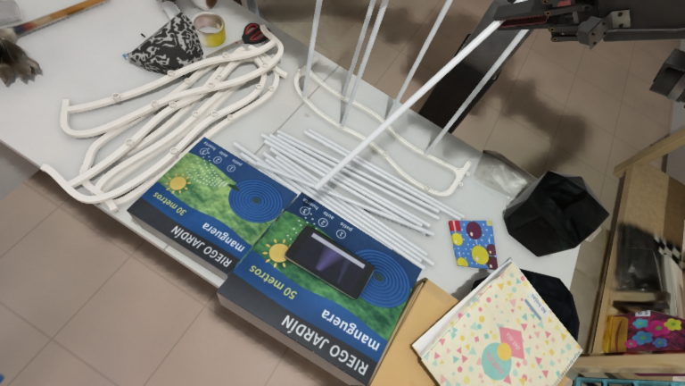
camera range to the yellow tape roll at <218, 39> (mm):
1038
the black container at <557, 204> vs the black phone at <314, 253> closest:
black phone
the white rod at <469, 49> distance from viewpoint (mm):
553
